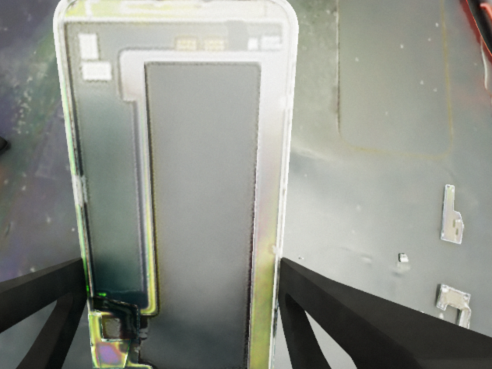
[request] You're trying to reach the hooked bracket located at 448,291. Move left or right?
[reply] Right.
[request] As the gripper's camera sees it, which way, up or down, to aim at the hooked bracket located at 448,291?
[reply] Down.
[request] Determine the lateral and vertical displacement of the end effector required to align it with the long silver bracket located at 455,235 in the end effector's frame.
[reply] 169 mm right, then 22 mm down.
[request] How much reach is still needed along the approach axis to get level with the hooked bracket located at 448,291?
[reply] Roughly 51 mm.
